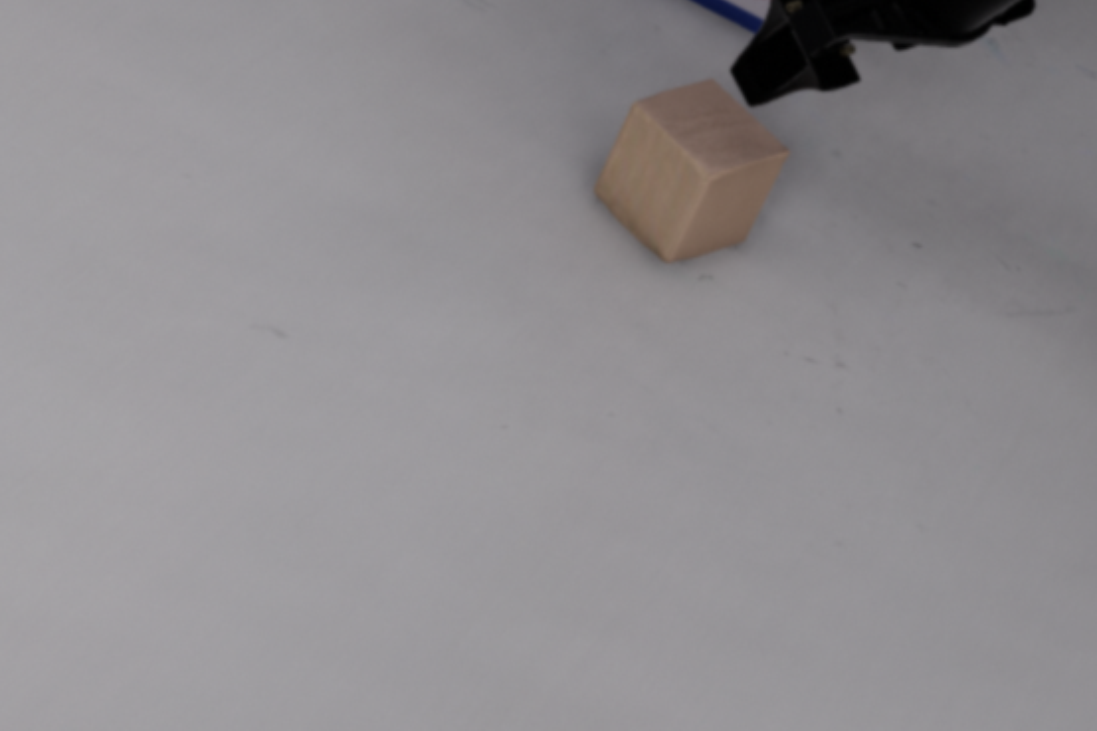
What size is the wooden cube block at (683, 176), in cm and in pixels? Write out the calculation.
Actual size: about 8.3 cm
Edge pixels: (630, 233), (746, 110)
Apparent size = sqrt((746 - 630)^2 + (233 - 110)^2) = 169 px
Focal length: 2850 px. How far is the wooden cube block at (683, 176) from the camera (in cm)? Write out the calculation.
Depth = focal length * actual size / apparent size = 2850 * 8.3 / 169 = 140.0 cm
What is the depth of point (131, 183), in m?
1.28
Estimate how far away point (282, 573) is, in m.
1.13
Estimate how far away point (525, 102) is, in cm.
144.2
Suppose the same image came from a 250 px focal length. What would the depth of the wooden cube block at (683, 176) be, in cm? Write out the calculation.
Depth = focal length * actual size / apparent size = 250 * 8.3 / 169 = 12.3 cm
